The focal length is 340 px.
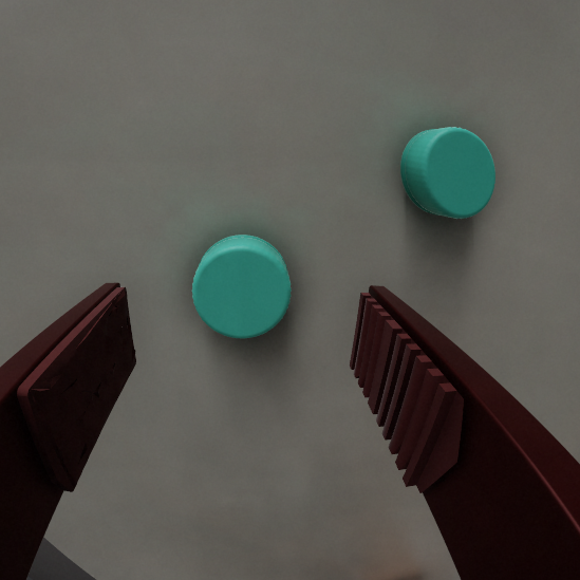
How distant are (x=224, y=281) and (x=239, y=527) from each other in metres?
0.165

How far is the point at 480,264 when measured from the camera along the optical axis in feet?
0.426

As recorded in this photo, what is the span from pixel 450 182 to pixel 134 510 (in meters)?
0.234

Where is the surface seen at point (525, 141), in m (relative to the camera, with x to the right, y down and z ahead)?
(0.104, -0.067, 0.114)

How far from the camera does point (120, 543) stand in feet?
0.564

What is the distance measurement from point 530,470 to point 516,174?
0.449ft

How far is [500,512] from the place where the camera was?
0.092ft

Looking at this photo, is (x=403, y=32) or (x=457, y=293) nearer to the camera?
(x=403, y=32)

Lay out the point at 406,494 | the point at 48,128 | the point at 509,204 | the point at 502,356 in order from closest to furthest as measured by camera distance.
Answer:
the point at 48,128 → the point at 509,204 → the point at 502,356 → the point at 406,494

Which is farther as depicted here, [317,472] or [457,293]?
[317,472]

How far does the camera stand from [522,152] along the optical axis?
0.379 ft

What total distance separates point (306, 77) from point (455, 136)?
5.3 cm

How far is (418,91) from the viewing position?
105 mm

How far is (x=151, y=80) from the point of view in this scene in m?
0.094

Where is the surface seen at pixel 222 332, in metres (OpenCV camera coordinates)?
(-0.022, 0.014, 0.109)

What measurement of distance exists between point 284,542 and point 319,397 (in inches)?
5.08

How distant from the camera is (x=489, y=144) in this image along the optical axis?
0.372 feet

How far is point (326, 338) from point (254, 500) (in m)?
0.108

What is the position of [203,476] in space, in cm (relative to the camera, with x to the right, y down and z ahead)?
(-4.4, 9.7, 15.2)

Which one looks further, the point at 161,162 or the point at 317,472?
the point at 317,472

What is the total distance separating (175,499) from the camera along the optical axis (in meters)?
0.157

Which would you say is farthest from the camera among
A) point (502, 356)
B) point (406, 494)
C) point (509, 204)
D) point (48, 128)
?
point (406, 494)

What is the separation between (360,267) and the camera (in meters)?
0.125
